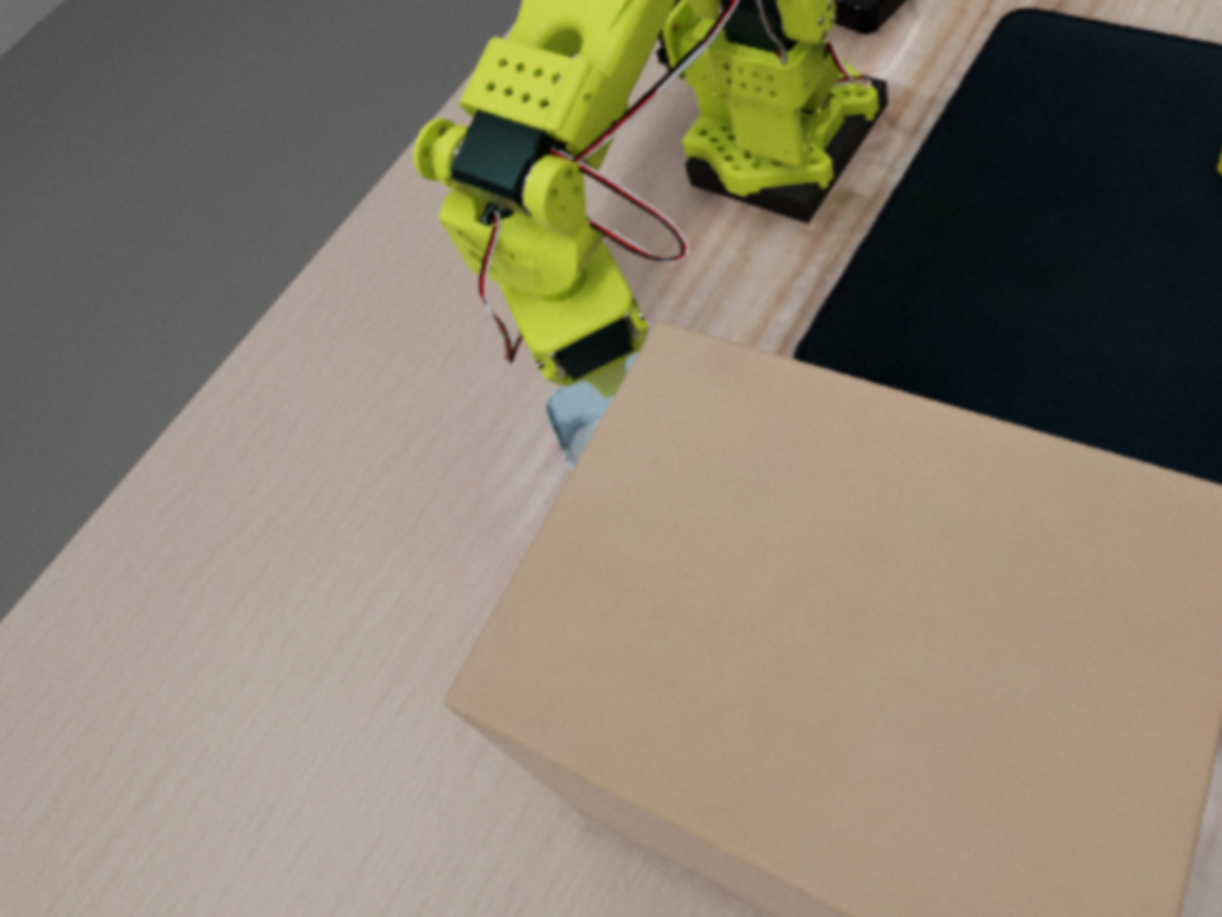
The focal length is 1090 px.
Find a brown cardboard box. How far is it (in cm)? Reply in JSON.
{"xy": [958, 659], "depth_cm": 30.2}
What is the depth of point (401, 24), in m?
2.073
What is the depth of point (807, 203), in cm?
59.5
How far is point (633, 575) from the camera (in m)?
0.339
